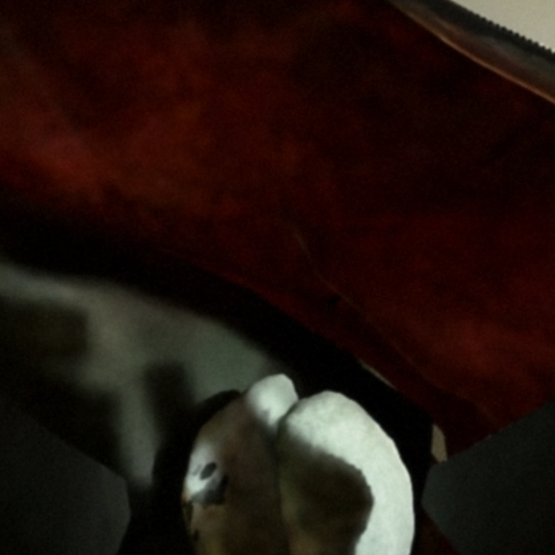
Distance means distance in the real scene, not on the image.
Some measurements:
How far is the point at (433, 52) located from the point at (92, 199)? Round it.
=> 20cm
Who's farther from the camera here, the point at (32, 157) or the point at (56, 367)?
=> the point at (32, 157)
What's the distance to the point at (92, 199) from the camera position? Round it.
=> 21cm
